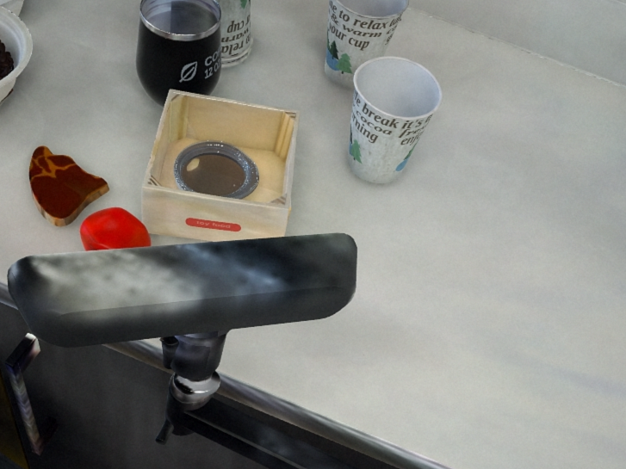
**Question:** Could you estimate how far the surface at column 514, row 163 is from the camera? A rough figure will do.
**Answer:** 90 centimetres.

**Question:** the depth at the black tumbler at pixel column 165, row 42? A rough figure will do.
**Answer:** 77 centimetres.

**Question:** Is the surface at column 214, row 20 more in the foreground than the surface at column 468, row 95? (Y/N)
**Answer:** Y.

